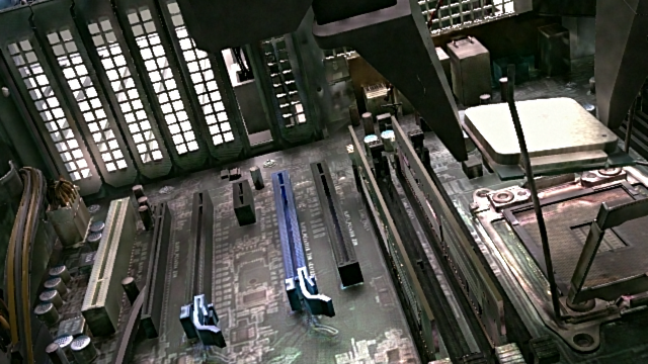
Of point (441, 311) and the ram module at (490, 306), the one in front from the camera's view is the ram module at (490, 306).
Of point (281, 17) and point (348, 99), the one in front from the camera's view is point (281, 17).
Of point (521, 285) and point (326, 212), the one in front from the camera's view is point (521, 285).
